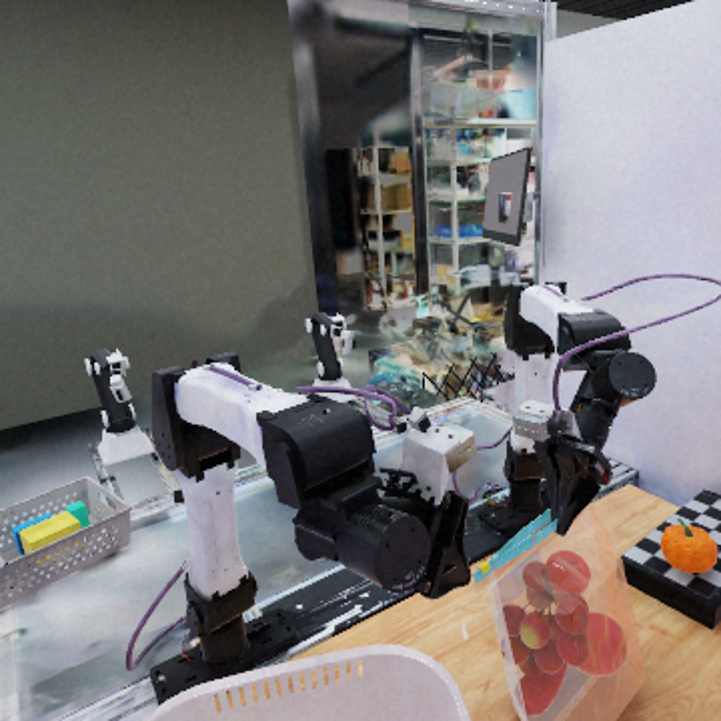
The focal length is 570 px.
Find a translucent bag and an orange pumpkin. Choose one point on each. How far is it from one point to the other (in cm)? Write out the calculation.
Translucent bag: at (531, 579), depth ≈ 65.5 cm
Orange pumpkin: at (699, 557), depth ≈ 87.8 cm
Gap across the image ≈ 31.4 cm
Depth gap = 87.8 − 65.5 = 22.3 cm
Straight-line distance = √(gap across the image² + depth gap²) = √(31.4² + 22.3²) = 38.5 cm
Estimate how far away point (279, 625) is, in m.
0.863
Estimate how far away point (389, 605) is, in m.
0.928
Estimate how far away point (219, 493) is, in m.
0.683
